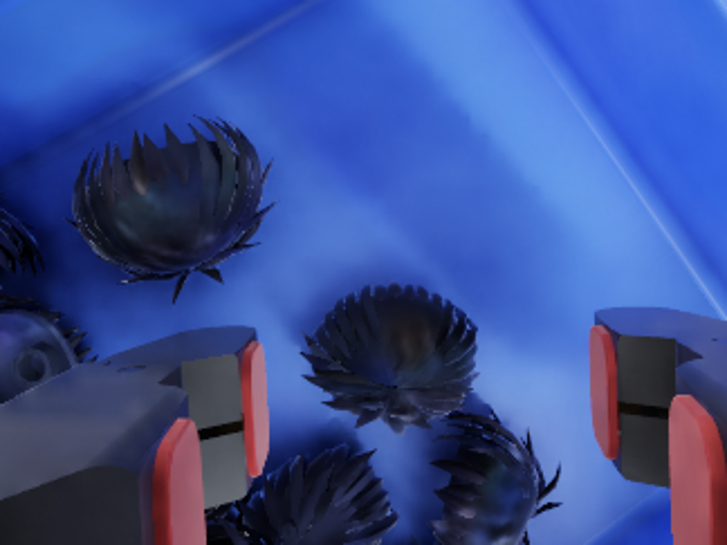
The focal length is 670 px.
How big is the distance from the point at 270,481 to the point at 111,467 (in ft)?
0.48

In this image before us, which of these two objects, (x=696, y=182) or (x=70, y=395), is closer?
(x=70, y=395)

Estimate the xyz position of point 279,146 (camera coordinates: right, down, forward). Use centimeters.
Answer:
(-3.2, -4.8, 25.7)

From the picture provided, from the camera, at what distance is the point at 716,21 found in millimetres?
176

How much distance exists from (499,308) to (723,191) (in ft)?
0.30

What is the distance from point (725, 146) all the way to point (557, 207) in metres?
0.07

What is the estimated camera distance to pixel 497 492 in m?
0.22

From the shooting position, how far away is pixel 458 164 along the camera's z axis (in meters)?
0.26

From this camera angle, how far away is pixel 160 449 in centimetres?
11.1

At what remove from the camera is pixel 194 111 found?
0.841 ft

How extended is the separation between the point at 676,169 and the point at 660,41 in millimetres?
54

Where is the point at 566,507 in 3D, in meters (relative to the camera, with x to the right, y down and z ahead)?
(0.080, 0.092, 0.262)

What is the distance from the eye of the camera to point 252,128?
257mm

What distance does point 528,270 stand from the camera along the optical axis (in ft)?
0.86

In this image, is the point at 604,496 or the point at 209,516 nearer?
the point at 209,516

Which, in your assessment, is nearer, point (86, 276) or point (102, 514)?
point (102, 514)

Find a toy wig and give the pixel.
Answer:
(422,337)

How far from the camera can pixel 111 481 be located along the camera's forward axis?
3.81 inches
